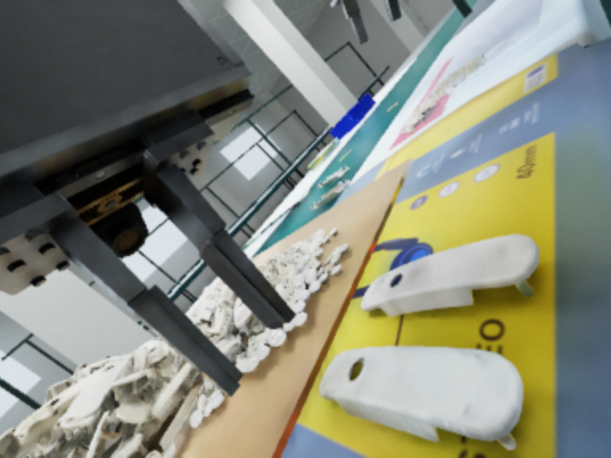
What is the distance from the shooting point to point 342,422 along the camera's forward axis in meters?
0.125

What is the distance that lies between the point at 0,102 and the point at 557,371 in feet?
0.566

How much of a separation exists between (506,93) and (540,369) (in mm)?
261

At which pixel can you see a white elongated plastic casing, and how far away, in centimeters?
(404, 388), 9.5 centimeters

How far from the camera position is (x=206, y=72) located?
11.4cm

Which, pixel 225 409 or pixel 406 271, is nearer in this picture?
pixel 406 271

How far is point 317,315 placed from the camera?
20.2 cm

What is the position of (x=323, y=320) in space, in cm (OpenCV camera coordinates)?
(1.1, 6.1, 19.1)

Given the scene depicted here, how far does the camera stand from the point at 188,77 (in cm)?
10.9

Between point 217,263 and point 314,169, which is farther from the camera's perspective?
point 314,169

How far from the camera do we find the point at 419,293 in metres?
0.127

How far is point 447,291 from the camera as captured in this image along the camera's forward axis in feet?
0.383

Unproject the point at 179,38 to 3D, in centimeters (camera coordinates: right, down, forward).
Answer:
(-5.1, -7.6, 11.3)

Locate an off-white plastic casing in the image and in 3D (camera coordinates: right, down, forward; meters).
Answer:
(104,379), at (-0.182, 0.135, 0.252)

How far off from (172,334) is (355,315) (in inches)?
4.56

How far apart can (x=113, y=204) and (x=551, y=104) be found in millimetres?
258

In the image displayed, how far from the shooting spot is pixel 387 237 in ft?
0.732

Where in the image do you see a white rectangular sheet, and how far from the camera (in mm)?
[497, 56], 370 mm

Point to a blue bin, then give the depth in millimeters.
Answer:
(360, 107), 1142 millimeters

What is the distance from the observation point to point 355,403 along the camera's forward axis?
0.363 ft
